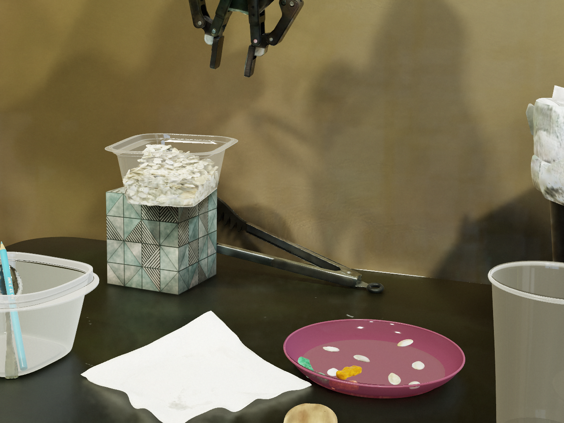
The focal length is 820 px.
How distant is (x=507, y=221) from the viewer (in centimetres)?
114.1

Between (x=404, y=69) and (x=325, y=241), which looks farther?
(x=325, y=241)

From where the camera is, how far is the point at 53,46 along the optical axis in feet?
4.329

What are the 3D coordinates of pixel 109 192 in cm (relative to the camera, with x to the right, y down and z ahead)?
(-23.0, -2.6, 108.8)

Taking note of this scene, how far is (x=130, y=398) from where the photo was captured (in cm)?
75.0

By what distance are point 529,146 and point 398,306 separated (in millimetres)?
287

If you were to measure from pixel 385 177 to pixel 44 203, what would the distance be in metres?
0.586

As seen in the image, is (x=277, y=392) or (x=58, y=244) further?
(x=58, y=244)

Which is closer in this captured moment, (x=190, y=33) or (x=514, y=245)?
(x=514, y=245)

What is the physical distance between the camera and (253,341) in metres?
0.919

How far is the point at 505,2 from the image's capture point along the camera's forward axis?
1089mm

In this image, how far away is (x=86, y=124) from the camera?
1327mm

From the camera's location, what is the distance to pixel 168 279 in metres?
1.075

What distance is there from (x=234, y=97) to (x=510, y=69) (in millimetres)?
405

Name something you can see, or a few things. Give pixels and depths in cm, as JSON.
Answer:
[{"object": "white napkin", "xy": [232, 368], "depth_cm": 83.5}, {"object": "translucent container", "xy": [23, 334], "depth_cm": 78.6}, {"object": "blue coloured pencil", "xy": [3, 255], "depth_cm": 90.1}]

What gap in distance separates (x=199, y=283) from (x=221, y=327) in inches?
9.70

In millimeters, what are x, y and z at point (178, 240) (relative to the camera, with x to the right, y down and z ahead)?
(-134, 37, 1060)

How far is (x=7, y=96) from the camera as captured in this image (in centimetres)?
136.5
